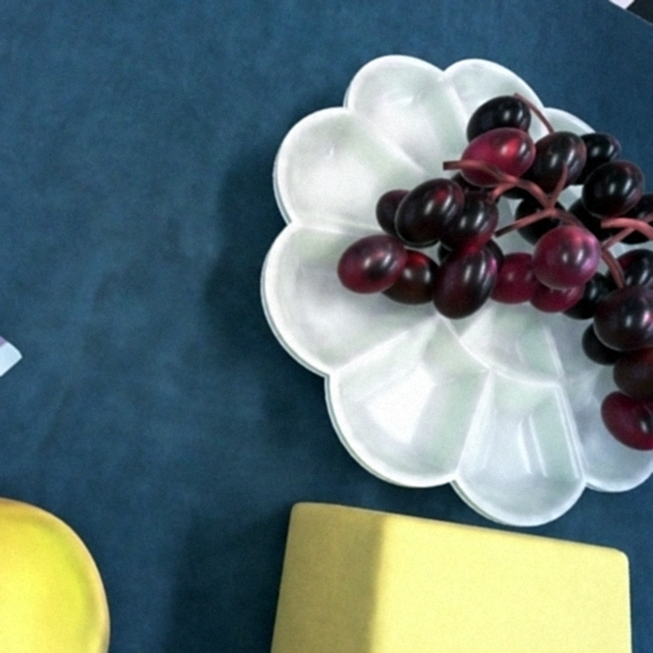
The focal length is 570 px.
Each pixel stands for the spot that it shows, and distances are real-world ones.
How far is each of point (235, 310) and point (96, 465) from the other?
0.07 meters

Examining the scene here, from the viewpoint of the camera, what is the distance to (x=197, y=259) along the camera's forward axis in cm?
19.5

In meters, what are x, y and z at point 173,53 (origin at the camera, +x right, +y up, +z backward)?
(-0.058, 0.103, -0.213)

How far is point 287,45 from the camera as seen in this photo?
233mm

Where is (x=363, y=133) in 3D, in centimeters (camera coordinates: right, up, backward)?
(1.3, 6.8, -19.9)

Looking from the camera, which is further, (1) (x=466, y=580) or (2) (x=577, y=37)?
(2) (x=577, y=37)

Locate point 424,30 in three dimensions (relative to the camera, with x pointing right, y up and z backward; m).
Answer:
(0.046, 0.138, -0.263)

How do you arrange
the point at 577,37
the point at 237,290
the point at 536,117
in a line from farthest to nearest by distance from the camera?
the point at 577,37 → the point at 536,117 → the point at 237,290

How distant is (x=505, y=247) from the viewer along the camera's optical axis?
21.7 cm

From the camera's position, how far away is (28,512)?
0.12m

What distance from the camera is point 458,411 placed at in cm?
18.6

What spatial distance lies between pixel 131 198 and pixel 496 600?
162 mm

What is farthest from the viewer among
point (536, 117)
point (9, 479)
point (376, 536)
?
point (536, 117)

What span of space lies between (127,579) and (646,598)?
0.651 feet

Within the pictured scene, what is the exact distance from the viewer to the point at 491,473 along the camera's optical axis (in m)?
0.19

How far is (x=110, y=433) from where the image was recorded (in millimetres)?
172

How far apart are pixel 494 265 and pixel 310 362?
2.41 inches

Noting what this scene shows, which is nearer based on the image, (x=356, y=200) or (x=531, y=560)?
(x=531, y=560)

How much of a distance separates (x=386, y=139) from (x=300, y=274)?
0.06m

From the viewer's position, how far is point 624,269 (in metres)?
0.19

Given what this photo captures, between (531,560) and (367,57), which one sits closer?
(531,560)

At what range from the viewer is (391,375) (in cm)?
18.7

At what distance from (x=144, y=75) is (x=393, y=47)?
0.368ft
